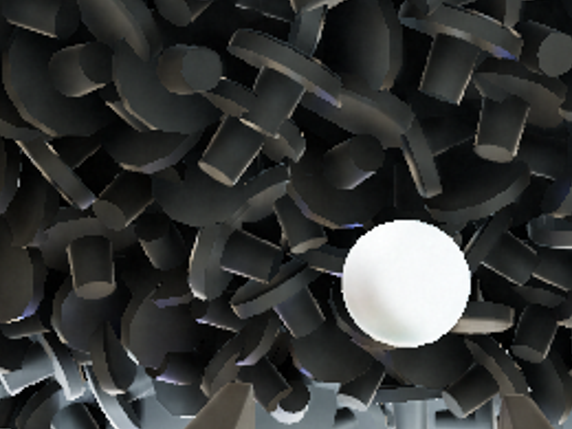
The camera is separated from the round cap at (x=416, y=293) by 5 inches.
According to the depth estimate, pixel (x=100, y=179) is 5 inches from the camera.
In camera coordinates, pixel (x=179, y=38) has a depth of 5 inches.
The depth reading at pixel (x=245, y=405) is 4 inches.
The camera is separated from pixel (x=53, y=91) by 5 inches.
